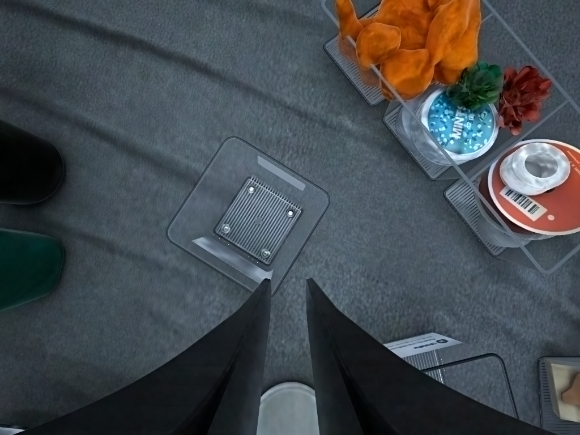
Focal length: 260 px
Measured against the red rosette at pixel (511, 98) and the clear bin at pixel (264, 222), the gripper tips sit closer to the clear bin.
Distance from the fingertips to the green rosette at pixel (487, 90): 27.5 cm.
Pixel (133, 228) is located 24.0 cm from the end effector's fingertips.
Pixel (77, 242) lies to the gripper's left.
The distance between the lens and pixel (77, 242) is 28.3 cm.
